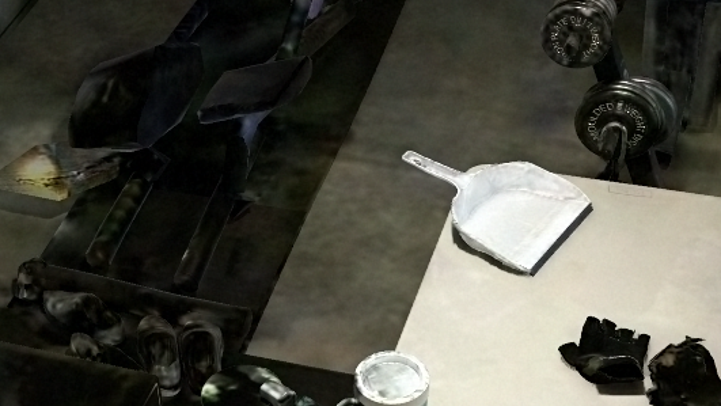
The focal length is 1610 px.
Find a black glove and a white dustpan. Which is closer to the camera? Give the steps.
Black glove: at (674, 378), depth ≈ 253.2 cm
White dustpan: at (522, 219), depth ≈ 288.7 cm
Comparison: 253.2 < 288.7
Answer: black glove
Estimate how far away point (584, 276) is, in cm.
276.6
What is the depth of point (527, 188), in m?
2.947
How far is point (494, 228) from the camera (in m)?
2.872
